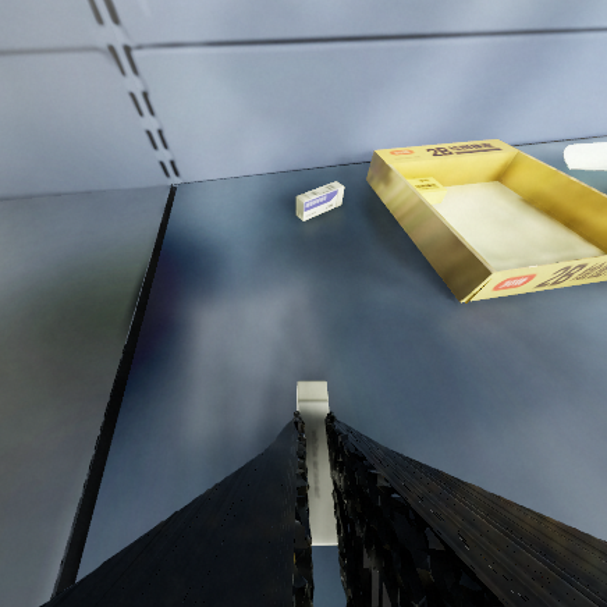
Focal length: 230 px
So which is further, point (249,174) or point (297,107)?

Point (249,174)

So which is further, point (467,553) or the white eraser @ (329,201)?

The white eraser @ (329,201)

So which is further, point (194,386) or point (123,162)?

Point (123,162)

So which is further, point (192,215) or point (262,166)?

Point (262,166)

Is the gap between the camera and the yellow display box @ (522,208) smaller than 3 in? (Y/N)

N

